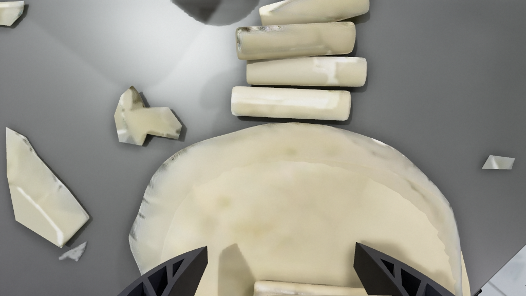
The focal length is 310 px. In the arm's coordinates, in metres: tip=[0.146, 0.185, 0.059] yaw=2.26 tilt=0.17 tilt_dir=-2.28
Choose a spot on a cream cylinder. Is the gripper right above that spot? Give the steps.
Cream cylinder: at (288, 39)
Going straight down, the gripper lands at: (279, 229)
Gap right in the image ≈ 0.005 m
Gap up in the image ≈ 0.121 m
Image right, in the arm's axes = (cos(yaw), sin(yaw)) = (cos(2.26), sin(2.26)) = (-0.636, 0.772)
Image up, in the arm's axes = (-sin(yaw), cos(yaw)) = (-0.772, -0.636)
Move = gap right × image right + gap up × image up = 0.005 × (-0.636, 0.772) + 0.121 × (-0.772, -0.636) = (-0.097, -0.073) m
Goal = tip + move = (0.146, 0.185) + (-0.097, -0.073) = (0.049, 0.112) m
Distance to move = √((-0.097)² + (-0.073)²) = 0.121 m
Lined up (within 0.02 m)? 0.121 ≥ 0.02, so no
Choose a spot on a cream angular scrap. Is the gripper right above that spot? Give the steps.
Cream angular scrap: at (144, 121)
Going straight down, the gripper lands at: (279, 229)
Gap right in the image ≈ -0.096 m
Gap up in the image ≈ 0.069 m
Image right, in the arm's axes = (cos(yaw), sin(yaw)) = (cos(2.26), sin(2.26)) = (-0.636, 0.772)
Image up, in the arm's axes = (-sin(yaw), cos(yaw)) = (-0.772, -0.636)
Move = gap right × image right + gap up × image up = -0.096 × (-0.636, 0.772) + 0.069 × (-0.772, -0.636) = (0.008, -0.118) m
Goal = tip + move = (0.146, 0.185) + (0.008, -0.118) = (0.154, 0.067) m
Distance to move = √(0.008² + (-0.118)²) = 0.118 m
Lined up (within 0.02 m)? 0.118 ≥ 0.02, so no
